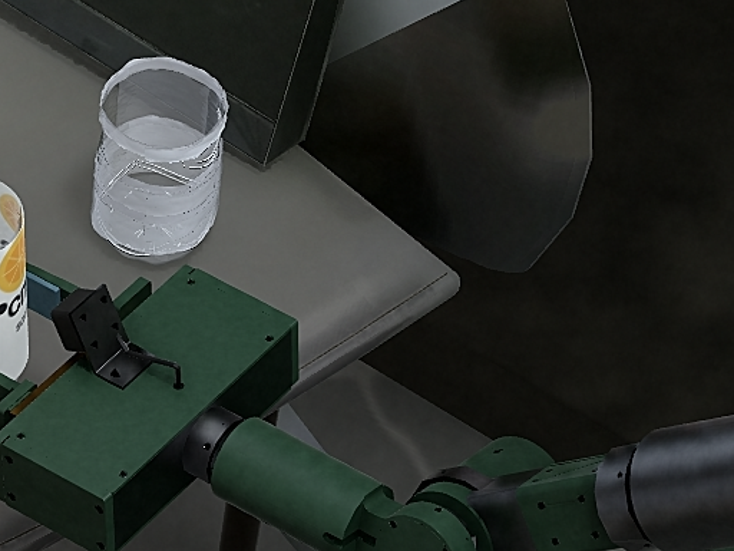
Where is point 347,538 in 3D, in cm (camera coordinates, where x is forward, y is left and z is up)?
(230.4, 0.9, -12.6)

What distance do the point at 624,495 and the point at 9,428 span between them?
1.019ft

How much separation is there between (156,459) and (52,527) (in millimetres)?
63

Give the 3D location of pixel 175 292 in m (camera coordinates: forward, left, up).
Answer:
(2.397, 0.095, -0.008)

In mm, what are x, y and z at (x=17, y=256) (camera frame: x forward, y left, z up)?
(2370, 172, 10)

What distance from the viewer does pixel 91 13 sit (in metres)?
2.65

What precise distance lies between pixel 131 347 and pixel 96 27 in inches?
13.07

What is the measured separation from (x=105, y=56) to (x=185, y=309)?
0.933 feet

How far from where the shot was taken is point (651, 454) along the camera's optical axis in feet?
7.26

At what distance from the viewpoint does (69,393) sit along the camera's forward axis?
2345 millimetres

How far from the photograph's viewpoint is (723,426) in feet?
7.20

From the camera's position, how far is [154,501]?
2.34 m

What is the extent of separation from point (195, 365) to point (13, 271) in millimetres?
102

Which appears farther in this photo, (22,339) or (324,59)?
(324,59)

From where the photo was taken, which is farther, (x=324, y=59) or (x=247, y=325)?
(x=324, y=59)

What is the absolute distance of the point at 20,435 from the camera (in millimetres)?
2324

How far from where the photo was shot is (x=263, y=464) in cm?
231.4

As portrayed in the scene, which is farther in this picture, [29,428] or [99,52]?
[99,52]

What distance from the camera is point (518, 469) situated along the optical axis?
232.4cm

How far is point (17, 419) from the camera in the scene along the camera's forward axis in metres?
2.33
